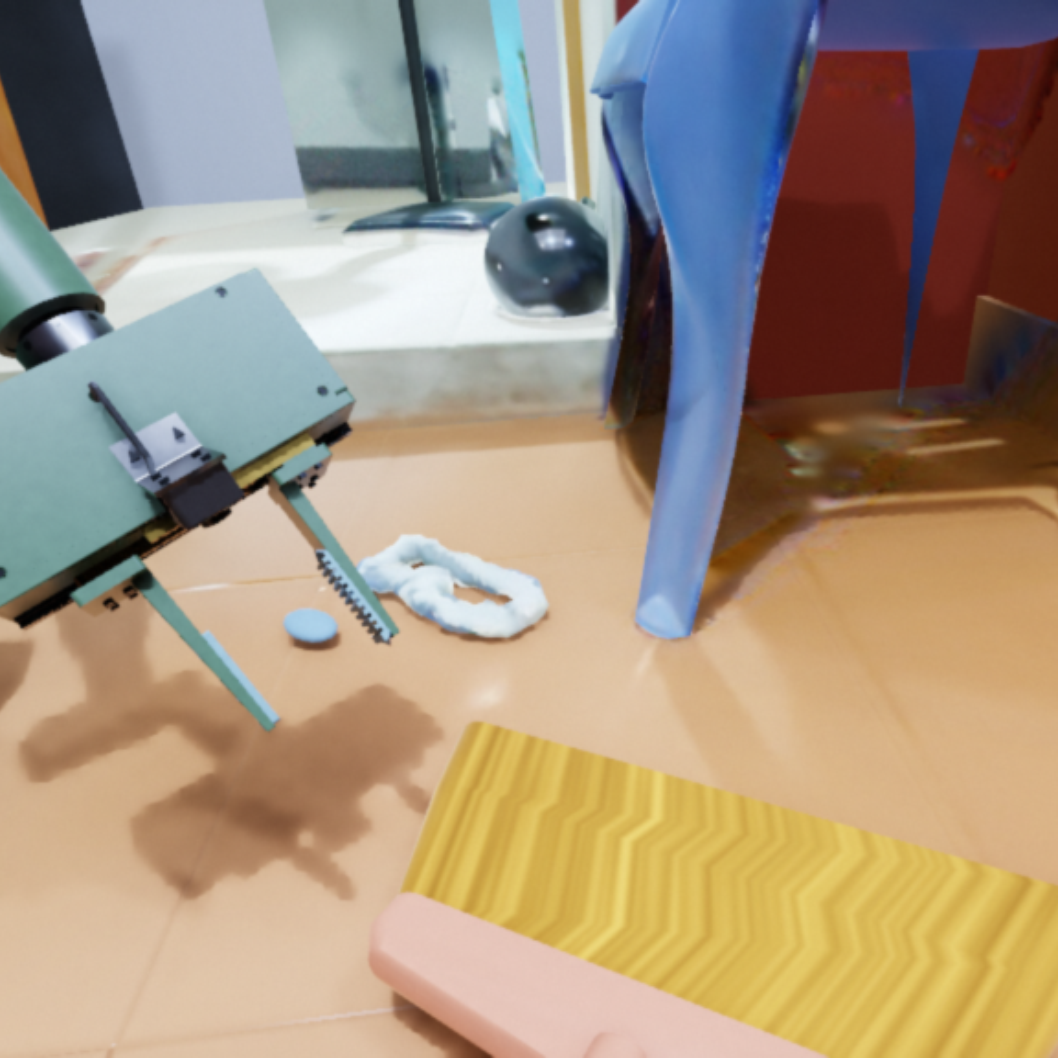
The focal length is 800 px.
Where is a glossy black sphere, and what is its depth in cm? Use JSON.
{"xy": [542, 247], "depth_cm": 101.2}
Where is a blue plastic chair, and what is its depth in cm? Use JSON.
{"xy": [686, 136], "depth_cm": 44.6}
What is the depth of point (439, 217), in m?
1.783
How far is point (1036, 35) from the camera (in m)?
0.593
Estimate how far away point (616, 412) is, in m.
0.981
